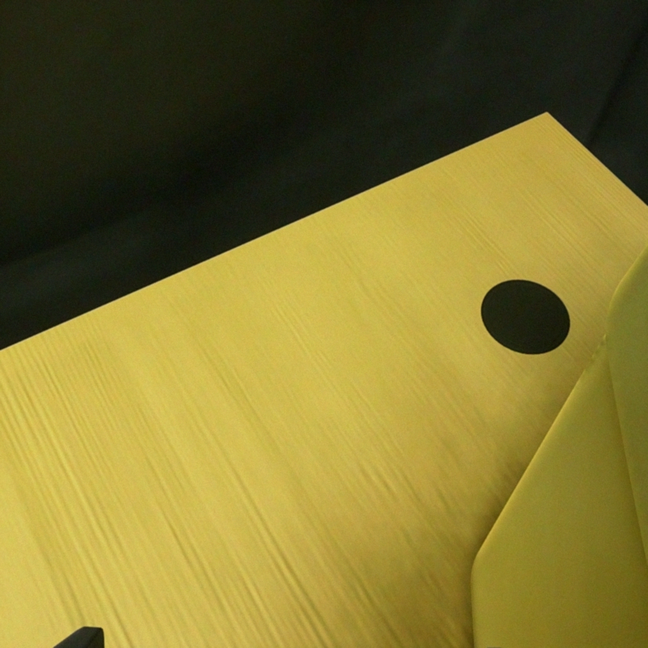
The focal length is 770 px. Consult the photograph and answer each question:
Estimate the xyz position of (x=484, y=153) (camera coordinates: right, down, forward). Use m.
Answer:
(0.123, -0.131, 0.592)

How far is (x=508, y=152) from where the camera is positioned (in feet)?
1.95

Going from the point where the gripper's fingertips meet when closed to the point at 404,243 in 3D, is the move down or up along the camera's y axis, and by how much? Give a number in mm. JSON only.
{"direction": "up", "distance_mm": 105}

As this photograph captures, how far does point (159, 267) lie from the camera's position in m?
0.67

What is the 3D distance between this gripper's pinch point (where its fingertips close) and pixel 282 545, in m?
0.33

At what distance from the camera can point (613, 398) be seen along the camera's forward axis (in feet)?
0.71

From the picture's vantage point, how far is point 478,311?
0.51 m

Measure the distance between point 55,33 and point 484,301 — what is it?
0.31 metres

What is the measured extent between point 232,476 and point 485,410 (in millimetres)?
158

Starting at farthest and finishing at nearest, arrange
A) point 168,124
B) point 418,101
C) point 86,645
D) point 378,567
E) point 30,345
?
point 418,101, point 168,124, point 30,345, point 378,567, point 86,645

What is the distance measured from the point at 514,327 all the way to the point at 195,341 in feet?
0.68

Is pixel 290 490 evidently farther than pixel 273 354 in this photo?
No

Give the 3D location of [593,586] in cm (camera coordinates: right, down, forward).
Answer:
(7.9, 7.7, 22.7)

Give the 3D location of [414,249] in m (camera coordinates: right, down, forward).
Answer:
(0.063, -0.052, 0.538)

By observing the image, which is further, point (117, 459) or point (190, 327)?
point (190, 327)

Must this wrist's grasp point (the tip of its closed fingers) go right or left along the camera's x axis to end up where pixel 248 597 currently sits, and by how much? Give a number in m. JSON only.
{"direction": "left", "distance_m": 0.036}

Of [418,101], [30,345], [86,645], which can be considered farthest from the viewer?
[418,101]

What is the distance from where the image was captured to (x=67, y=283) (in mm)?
610

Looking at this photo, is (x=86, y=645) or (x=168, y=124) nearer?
(x=86, y=645)

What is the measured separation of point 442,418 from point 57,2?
32.5 centimetres

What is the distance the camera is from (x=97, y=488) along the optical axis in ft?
1.43

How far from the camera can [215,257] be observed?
526 millimetres

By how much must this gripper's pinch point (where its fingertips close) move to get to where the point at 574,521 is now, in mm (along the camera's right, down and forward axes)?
(84, 15, 140)

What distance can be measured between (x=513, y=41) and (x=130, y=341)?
53.2 cm

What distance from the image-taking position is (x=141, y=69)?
488mm

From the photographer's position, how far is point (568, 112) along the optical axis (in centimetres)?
97.4

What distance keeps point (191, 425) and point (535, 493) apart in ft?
0.75
